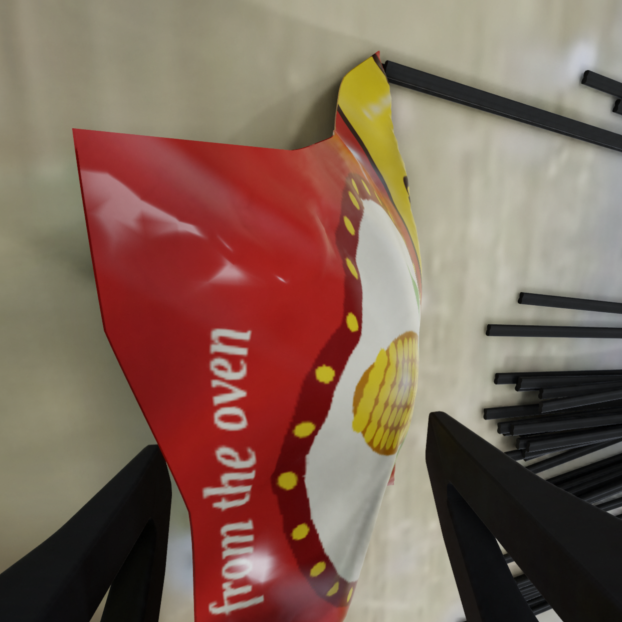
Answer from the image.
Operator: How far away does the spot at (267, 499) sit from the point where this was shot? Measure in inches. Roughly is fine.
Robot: 3in.
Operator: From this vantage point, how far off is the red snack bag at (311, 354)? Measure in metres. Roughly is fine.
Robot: 0.07m.
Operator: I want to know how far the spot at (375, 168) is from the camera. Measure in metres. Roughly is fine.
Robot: 0.13m.
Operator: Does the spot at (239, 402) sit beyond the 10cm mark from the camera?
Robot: No.
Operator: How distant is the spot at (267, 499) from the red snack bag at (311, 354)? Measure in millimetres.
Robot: 20mm.
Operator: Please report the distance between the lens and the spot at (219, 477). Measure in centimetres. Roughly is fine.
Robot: 6cm.
